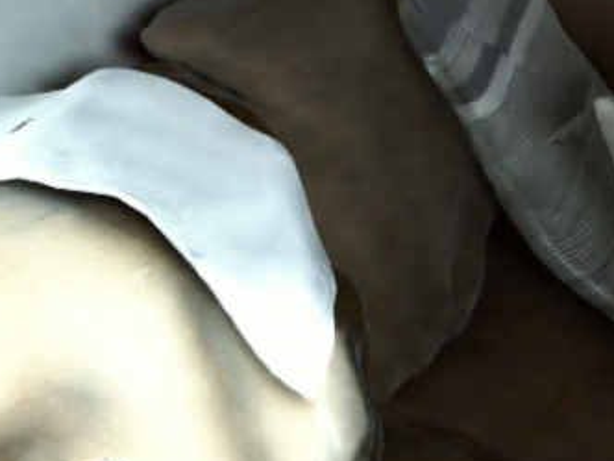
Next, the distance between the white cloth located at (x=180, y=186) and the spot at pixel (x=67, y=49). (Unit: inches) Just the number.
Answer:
14.7
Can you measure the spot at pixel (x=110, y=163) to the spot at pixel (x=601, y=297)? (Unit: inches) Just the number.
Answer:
25.7
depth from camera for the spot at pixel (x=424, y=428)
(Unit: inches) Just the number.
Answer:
50.9
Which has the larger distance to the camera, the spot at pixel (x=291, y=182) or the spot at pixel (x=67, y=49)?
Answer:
spot at pixel (x=67, y=49)
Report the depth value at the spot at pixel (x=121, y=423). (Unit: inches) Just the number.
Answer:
32.3
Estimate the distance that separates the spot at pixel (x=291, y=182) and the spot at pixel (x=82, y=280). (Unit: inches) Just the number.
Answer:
9.7
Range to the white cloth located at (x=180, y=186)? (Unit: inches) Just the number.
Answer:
37.7
